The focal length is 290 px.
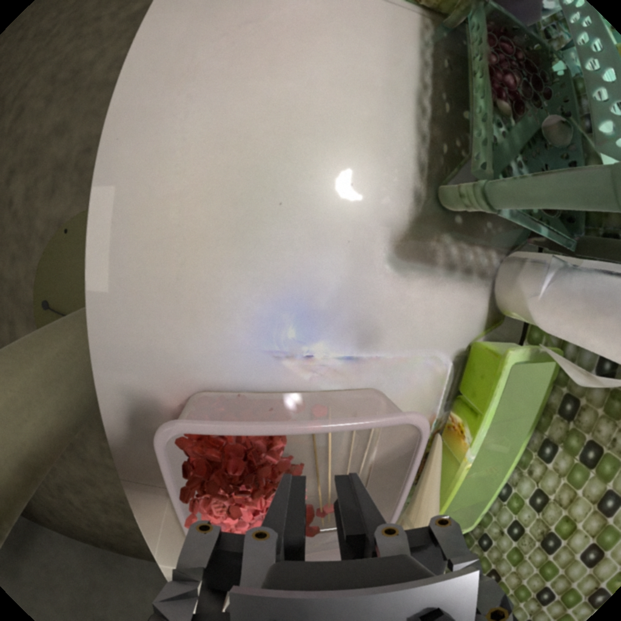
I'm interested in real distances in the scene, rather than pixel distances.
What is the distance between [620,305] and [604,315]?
0.056 ft

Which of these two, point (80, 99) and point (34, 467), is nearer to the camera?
point (34, 467)

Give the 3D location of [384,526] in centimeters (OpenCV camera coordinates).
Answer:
(2.5, 7.5, 7.7)

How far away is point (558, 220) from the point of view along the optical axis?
23.4 cm

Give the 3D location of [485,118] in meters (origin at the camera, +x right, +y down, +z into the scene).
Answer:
(0.172, -0.188, 0.199)

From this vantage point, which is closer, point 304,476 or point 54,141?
point 304,476

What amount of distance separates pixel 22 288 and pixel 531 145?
162.5 centimetres

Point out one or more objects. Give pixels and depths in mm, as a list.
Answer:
- small rounded ball [553, 130]: 192 mm
- white paper towel roll [553, 284]: 198 mm

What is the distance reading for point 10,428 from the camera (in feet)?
0.468

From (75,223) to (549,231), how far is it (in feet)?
2.887

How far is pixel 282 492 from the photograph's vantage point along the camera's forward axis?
113mm

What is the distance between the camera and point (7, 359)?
0.186 m

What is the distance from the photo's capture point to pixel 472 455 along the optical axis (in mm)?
242

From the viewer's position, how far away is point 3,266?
2.463 feet

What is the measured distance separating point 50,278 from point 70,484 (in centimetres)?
144.5

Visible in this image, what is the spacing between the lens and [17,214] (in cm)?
71.9

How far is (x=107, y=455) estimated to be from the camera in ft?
3.438

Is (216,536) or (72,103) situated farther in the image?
(72,103)
